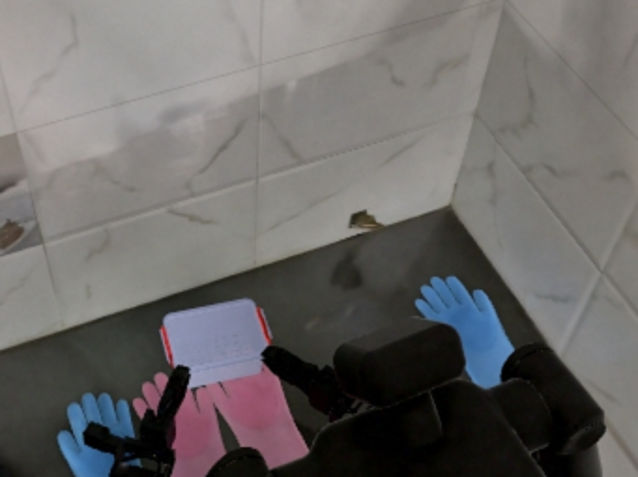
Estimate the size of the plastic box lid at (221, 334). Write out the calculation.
True size: about 18.9 cm
Edge pixels: (170, 345), (261, 326)
Size in pixels = sqrt((261 - 170)^2 + (345 - 326)^2) = 93 px
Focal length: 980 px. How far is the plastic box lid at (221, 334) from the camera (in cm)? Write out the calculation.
Depth = focal length * true size / size in pixels = 980 * 18.9 / 93 = 199.2 cm
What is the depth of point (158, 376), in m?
2.04
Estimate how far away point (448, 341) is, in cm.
123.6
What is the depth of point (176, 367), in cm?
190.7
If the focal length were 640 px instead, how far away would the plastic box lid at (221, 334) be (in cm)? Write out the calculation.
Depth = focal length * true size / size in pixels = 640 * 18.9 / 93 = 130.1 cm
